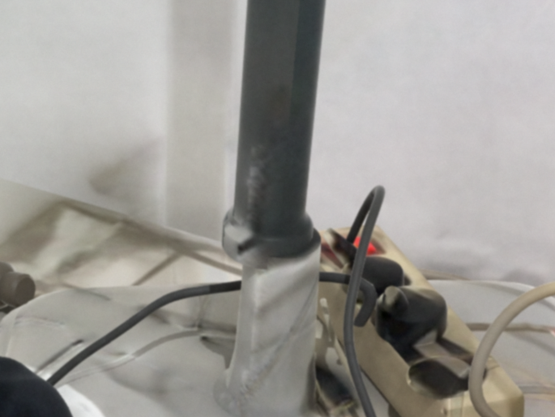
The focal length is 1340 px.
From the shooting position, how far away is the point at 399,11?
2.591 ft

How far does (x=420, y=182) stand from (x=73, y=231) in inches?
10.33

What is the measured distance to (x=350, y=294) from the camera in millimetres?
599

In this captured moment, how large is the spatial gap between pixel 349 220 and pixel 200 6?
16.7cm

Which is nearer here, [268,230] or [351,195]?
[268,230]

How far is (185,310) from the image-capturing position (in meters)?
0.745

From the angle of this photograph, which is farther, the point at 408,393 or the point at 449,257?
the point at 449,257

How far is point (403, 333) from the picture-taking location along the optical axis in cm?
64.0

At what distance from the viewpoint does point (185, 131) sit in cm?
91.0

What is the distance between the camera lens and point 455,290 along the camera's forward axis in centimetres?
76.2

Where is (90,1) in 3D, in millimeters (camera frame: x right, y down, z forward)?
(-125, -139, 908)

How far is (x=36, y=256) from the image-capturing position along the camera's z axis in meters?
0.916

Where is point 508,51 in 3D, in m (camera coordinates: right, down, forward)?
(0.132, -0.090, 0.763)

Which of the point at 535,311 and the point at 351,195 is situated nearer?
the point at 535,311

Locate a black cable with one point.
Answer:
[75,358]

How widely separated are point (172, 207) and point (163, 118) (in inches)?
2.60

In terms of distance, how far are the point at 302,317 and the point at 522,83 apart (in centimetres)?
22.5

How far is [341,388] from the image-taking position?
2.220ft
